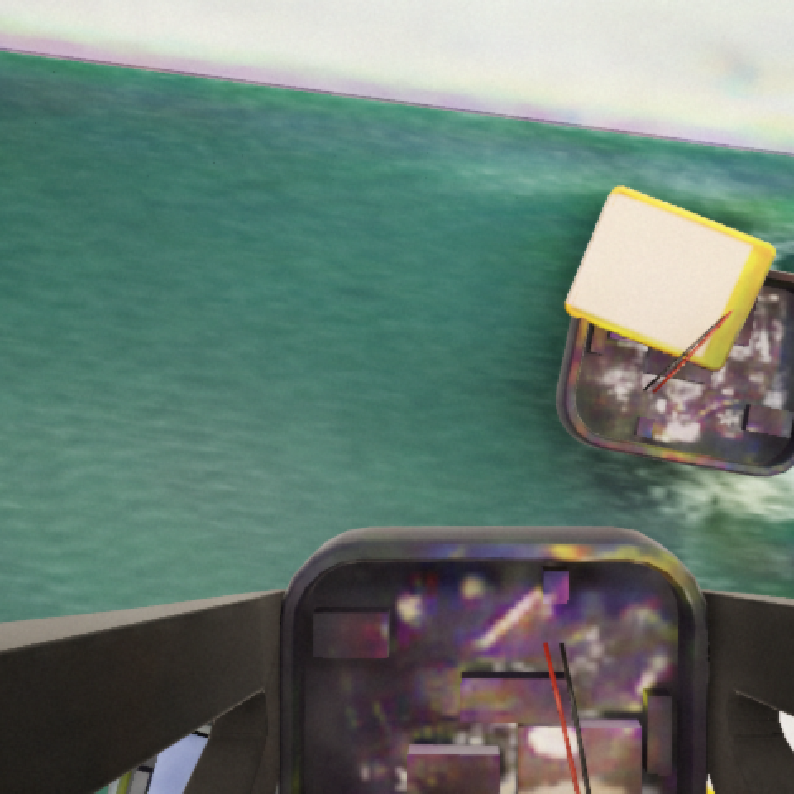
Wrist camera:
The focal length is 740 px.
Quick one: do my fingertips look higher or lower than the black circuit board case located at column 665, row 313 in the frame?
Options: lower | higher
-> lower
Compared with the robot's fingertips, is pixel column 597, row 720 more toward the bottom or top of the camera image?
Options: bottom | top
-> bottom
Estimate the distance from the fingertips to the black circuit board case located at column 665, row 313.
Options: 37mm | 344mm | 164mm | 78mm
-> 78mm
